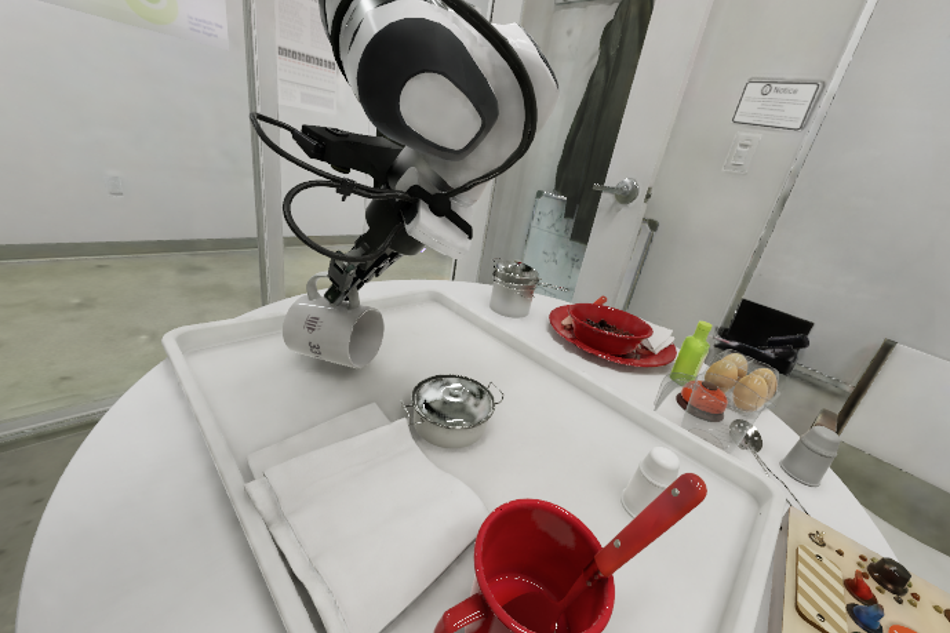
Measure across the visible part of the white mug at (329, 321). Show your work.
Real size ~ 12.2 cm
Opposite edges: (293, 303), (379, 347)
Size in the image = sqrt((379 - 293)**2 + (347 - 303)**2) = 97 px
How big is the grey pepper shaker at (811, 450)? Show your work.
Real size ~ 7.8 cm
Opposite edges: (795, 480), (825, 427)
Size in the image = sqrt((825 - 795)**2 + (480 - 427)**2) = 61 px
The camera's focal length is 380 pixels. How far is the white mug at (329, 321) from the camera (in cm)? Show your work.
Depth = focal length * real size / size in the image = 380 * 12.2 / 97 = 47.8 cm
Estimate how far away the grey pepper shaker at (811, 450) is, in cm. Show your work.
Depth = focal length * real size / size in the image = 380 * 7.8 / 61 = 48.6 cm
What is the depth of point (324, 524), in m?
0.29
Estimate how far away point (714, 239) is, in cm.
132.3
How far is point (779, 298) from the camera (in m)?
1.21
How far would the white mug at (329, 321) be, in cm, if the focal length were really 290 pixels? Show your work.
Depth = focal length * real size / size in the image = 290 * 12.2 / 97 = 36.5 cm
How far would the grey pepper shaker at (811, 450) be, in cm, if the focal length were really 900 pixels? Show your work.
Depth = focal length * real size / size in the image = 900 * 7.8 / 61 = 115.1 cm
